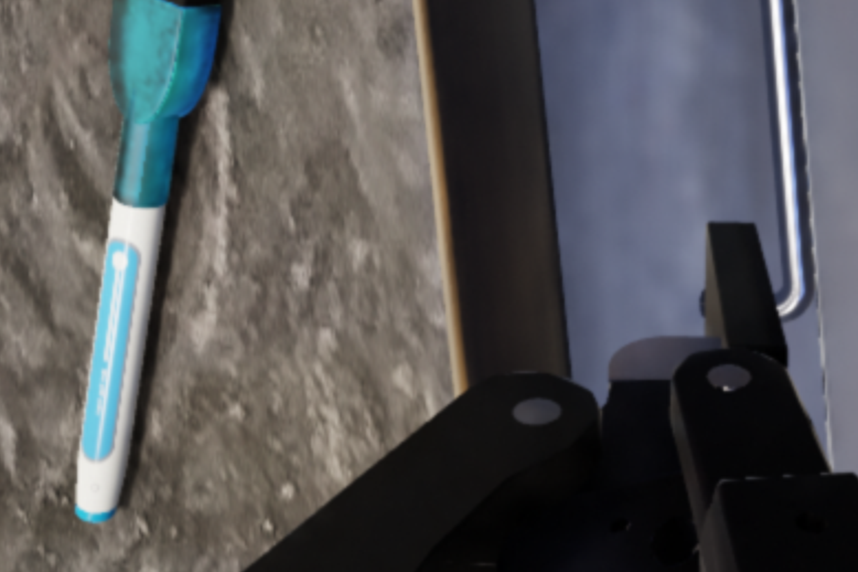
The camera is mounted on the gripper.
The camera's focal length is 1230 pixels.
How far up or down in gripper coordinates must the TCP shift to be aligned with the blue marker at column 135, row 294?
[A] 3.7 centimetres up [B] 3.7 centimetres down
[B]
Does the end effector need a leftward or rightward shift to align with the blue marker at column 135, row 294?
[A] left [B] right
[A]
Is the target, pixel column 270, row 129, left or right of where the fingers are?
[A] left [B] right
[A]
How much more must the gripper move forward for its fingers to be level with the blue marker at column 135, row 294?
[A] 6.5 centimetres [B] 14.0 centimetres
[A]
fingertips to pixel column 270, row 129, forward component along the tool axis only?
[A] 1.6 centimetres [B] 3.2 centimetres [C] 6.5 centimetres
[C]
